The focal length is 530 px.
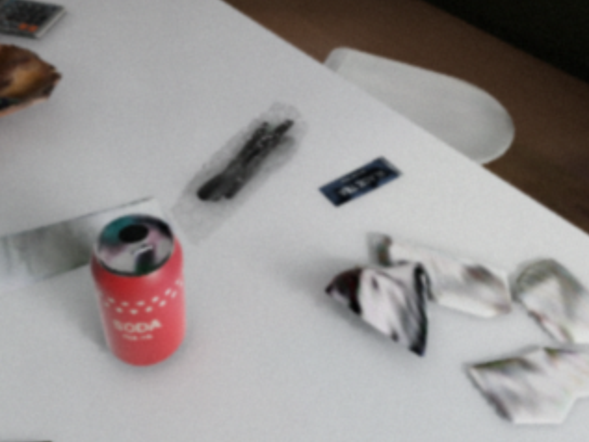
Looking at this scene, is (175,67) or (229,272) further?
(175,67)

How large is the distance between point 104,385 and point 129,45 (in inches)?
21.29

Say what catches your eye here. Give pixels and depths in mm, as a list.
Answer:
- flat whitish slab (480, 294): 528 mm
- red soda can (125, 296): 367 mm
- mottled white grey slab (569, 314): 523 mm

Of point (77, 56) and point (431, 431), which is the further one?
point (77, 56)

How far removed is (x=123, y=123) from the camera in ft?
2.145

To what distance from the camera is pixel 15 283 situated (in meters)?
0.483

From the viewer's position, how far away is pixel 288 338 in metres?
0.480

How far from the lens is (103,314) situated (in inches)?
15.81

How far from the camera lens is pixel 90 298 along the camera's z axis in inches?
19.02

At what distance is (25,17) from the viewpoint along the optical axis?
2.548 ft

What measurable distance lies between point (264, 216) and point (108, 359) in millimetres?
212

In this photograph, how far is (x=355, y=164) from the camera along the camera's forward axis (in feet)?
2.139

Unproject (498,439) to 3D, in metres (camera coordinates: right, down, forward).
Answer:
(0.161, 0.169, 0.443)

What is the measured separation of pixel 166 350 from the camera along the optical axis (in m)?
0.435

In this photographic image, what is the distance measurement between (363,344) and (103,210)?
29.5cm

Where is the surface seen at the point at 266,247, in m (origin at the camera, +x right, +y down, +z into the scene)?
(-0.030, 0.024, 0.546)

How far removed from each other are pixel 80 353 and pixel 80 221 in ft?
0.482

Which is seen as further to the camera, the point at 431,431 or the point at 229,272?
the point at 229,272
